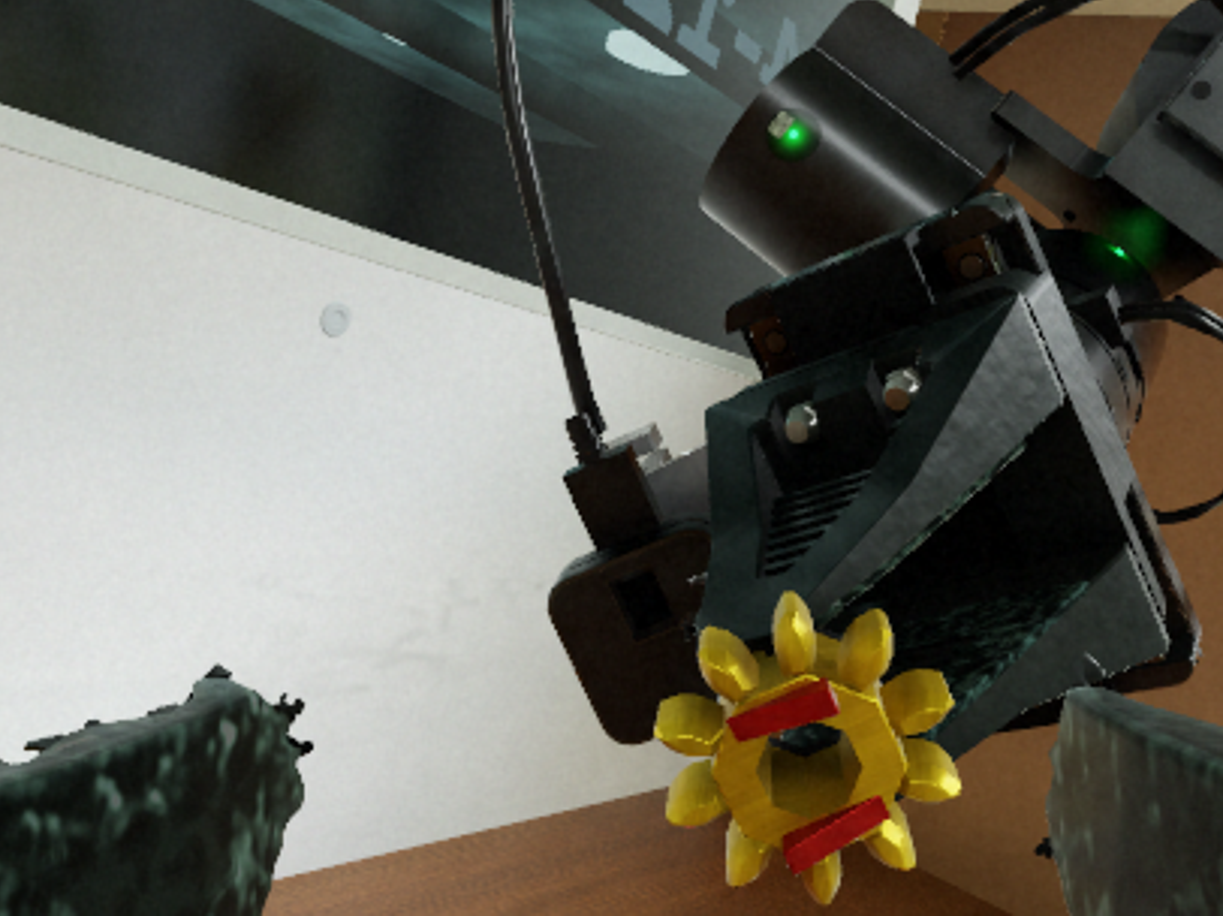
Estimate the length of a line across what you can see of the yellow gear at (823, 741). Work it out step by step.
Physical size ≈ 3.9 cm
Endpoints: (666, 808), (948, 688)
Size in the image = sqrt((948 - 666)^2 + (808 - 688)^2) = 306 px
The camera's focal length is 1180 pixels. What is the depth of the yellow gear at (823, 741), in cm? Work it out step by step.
Distance = focal length * physical size / size in the image = 1180 * 3.9 / 306 = 15.0 cm
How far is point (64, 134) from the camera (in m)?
0.57
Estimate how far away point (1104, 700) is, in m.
0.09
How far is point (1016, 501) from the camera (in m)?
0.22
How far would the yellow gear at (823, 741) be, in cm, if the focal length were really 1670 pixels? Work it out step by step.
Distance = focal length * physical size / size in the image = 1670 * 3.9 / 306 = 21.3 cm
